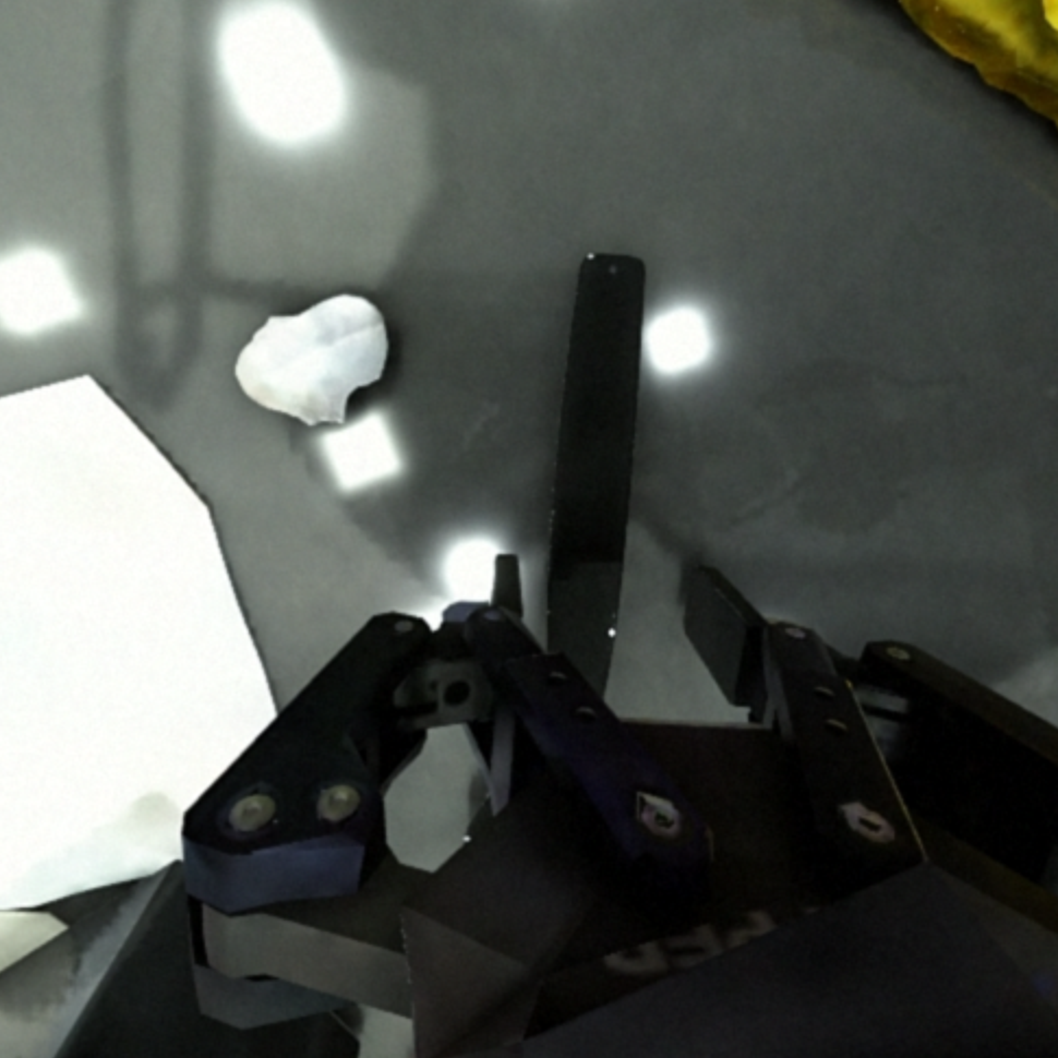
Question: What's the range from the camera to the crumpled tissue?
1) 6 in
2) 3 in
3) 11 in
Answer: 1

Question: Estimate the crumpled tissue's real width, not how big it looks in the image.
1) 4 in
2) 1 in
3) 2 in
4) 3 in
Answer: 2

